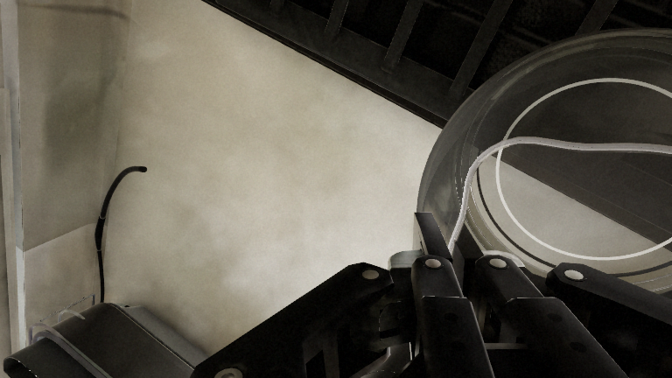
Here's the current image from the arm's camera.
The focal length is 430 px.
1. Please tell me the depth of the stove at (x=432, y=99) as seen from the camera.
Roughly 11.7in from the viewpoint.
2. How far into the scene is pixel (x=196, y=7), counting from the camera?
Roughly 15.6in from the viewpoint.
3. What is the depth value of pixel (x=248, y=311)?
20.0in.
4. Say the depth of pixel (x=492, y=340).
About 4.9in from the camera.
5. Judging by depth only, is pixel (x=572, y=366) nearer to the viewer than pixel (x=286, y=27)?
Yes.
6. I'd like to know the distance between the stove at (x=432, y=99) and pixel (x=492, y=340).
~8.0in
